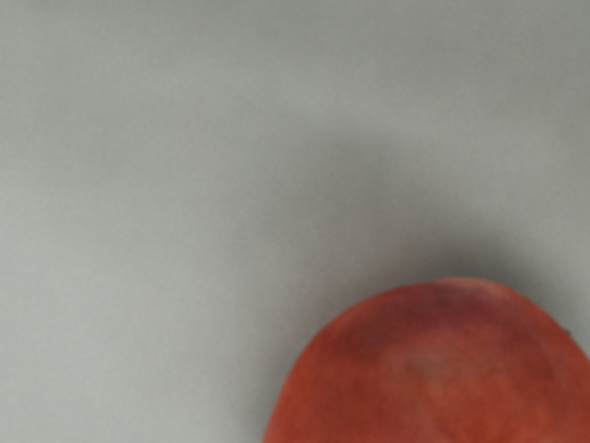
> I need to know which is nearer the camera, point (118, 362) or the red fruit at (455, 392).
red fruit at (455, 392)
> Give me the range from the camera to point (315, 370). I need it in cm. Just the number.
18.6
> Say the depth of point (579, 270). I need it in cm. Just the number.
22.5
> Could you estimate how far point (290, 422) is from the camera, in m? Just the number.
0.189
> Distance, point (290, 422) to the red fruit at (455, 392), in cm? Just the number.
2.8
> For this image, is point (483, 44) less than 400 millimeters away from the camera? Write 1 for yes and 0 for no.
1
